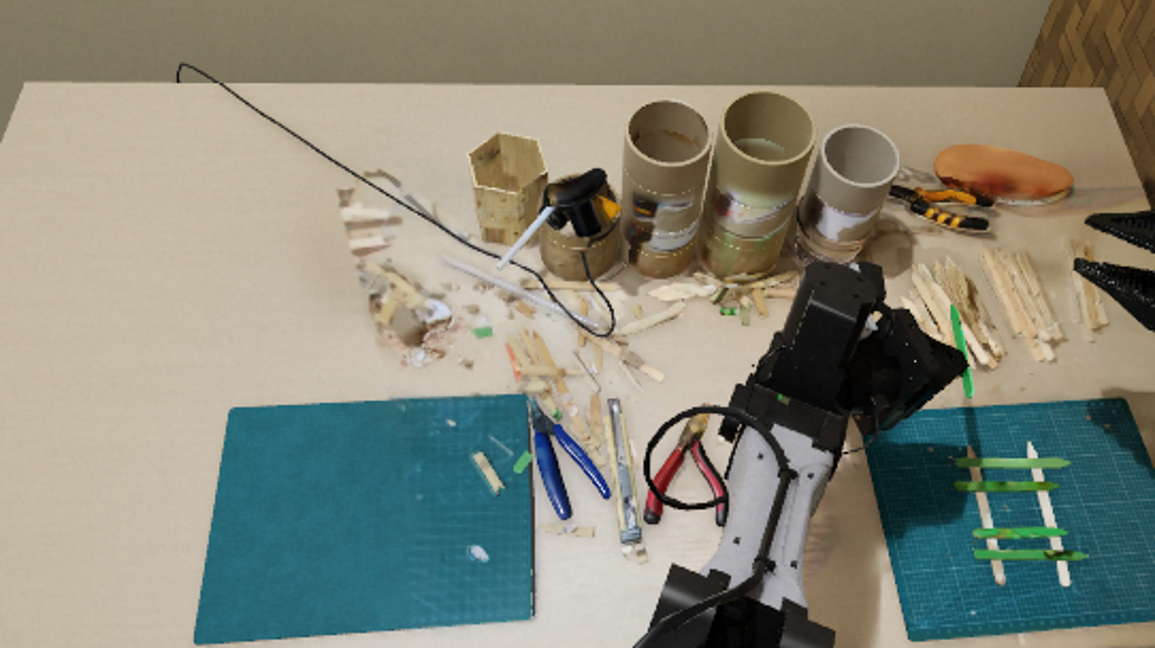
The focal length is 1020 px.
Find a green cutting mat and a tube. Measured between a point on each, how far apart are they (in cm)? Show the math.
Green cutting mat: pixel (930, 540), depth ≈ 98.6 cm
Tube: pixel (851, 209), depth ≈ 103.5 cm
Offset across the image ≈ 32.4 cm
Depth offset = 103.5 - 98.6 = 4.9 cm
Straight-line distance = √(offset across the image² + depth offset²) = √(32.4² + 4.9²) = 32.8 cm
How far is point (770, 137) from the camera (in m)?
1.074
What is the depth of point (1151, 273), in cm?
86.1
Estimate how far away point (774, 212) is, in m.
1.035
